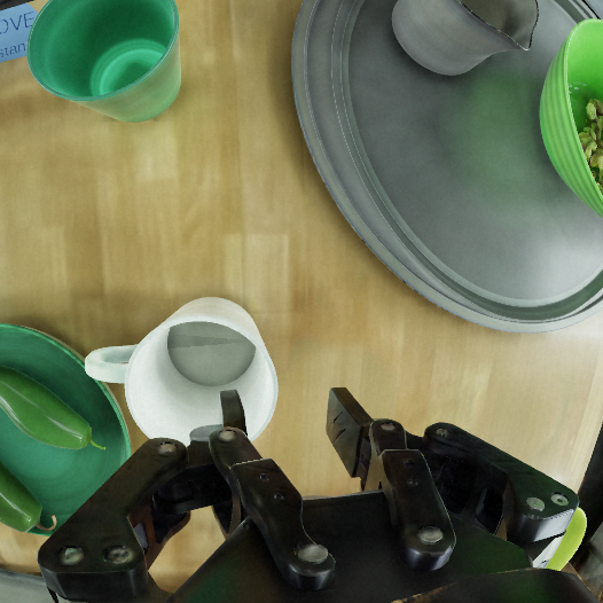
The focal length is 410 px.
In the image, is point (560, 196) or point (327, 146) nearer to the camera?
point (327, 146)

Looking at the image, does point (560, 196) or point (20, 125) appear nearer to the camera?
point (20, 125)

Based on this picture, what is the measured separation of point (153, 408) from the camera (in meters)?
0.20

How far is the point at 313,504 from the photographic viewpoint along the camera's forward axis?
0.294 ft

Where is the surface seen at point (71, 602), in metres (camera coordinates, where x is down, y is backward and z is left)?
(0.060, -0.055, 0.043)

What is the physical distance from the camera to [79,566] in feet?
0.19

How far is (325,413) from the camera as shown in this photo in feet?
0.92

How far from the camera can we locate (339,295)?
268 mm

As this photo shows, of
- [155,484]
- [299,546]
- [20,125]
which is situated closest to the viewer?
[299,546]

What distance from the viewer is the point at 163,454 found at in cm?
10.2

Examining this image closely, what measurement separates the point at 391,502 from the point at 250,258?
19.2cm

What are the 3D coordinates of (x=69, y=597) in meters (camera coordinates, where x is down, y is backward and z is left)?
(0.059, -0.055, 0.043)

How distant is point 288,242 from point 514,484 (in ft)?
0.64

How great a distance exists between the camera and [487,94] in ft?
0.85

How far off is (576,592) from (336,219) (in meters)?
0.24

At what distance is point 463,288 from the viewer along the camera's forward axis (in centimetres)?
27.7

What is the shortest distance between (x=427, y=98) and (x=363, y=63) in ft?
0.16

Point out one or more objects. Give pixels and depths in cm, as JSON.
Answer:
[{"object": "green cup", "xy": [89, 54], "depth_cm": 19.2}, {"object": "silver metal pitcher", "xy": [437, 7], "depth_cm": 18.1}]
